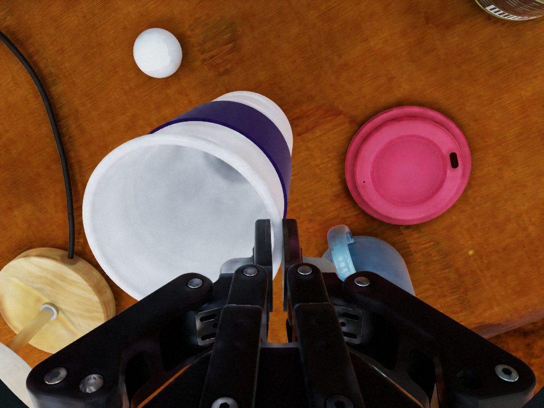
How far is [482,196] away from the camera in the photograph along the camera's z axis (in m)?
0.359

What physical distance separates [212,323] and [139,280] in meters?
0.088

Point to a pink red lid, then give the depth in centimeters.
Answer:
(382,161), 34.4 centimeters

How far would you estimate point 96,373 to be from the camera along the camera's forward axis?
4.38 inches

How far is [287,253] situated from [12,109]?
1.198ft

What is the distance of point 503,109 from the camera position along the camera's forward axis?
0.338 metres

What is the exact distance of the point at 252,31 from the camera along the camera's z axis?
34.9 cm

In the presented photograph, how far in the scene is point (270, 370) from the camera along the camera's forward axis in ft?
0.375

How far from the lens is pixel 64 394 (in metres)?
0.105

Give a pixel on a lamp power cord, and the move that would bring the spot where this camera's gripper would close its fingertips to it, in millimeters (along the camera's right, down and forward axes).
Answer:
(2, 36), offset (-234, -159, 187)

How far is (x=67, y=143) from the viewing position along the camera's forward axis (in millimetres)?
409

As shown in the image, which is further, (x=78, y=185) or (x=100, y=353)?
(x=78, y=185)

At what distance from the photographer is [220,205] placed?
300 millimetres

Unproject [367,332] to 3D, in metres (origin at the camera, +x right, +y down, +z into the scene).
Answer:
(0.032, 0.043, 0.147)

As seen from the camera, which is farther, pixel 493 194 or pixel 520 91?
pixel 493 194

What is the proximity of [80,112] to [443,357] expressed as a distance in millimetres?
377

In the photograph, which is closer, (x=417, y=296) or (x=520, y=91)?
(x=520, y=91)

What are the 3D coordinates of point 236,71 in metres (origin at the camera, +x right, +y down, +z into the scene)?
(-0.029, -0.107, 0.361)

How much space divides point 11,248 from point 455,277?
0.432 metres
